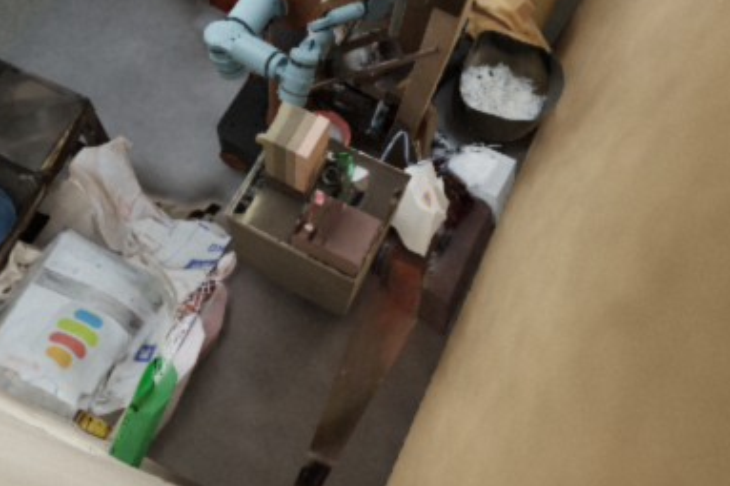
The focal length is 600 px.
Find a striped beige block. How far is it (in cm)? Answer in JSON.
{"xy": [292, 178], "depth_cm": 158.5}
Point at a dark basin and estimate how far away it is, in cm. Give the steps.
Location: (523, 56)
Opposite edges: (457, 72), (554, 106)
Size in pixels = √((554 − 457)² + (106 − 72)²) = 103 px
True size ≈ 37.9 cm
Distance from the camera = focal length × true size ÷ size in pixels = 600 × 37.9 ÷ 103 = 220.8 cm
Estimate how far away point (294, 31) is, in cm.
210.9
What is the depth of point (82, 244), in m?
2.210
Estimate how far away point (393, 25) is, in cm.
165.5
